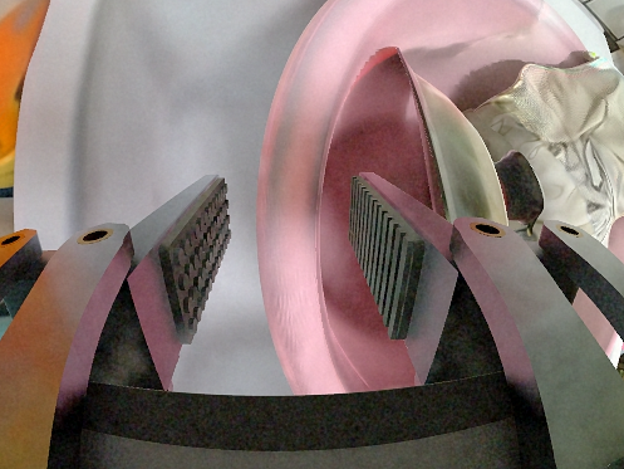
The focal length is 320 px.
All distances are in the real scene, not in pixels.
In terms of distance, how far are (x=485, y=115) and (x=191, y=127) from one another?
262 mm

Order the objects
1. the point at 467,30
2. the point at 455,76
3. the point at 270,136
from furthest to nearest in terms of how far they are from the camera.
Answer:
the point at 455,76 → the point at 467,30 → the point at 270,136

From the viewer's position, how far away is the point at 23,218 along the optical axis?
0.337 feet

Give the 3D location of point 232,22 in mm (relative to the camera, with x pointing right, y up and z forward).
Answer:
(-52, 149, 187)

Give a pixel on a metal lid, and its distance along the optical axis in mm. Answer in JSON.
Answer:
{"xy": [465, 182], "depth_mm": 117}

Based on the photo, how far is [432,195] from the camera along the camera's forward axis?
0.319 metres

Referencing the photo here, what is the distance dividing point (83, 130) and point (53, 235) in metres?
0.048

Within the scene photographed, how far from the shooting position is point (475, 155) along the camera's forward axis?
0.130 meters

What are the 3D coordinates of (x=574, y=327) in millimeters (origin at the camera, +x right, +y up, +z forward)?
(24, -8, 22)

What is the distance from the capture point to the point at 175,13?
0.539 ft

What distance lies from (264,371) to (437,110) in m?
0.254

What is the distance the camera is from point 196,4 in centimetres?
16.2

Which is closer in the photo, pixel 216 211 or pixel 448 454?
pixel 448 454

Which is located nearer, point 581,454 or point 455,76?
point 581,454

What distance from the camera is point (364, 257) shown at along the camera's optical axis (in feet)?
0.284

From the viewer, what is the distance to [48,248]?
0.350 ft

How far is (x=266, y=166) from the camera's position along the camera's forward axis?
0.108 metres

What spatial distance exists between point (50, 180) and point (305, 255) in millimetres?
115
